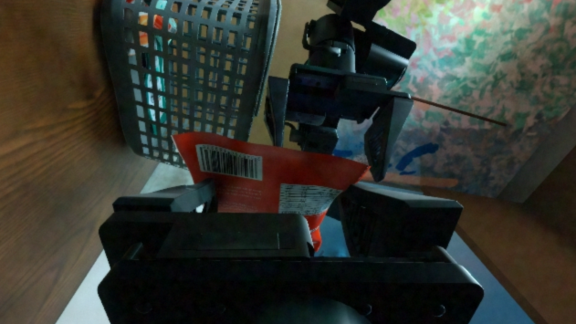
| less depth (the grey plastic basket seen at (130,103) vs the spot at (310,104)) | The spot at (310,104) |
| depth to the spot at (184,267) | 5.9 centimetres |
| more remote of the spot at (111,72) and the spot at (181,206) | The spot at (111,72) |
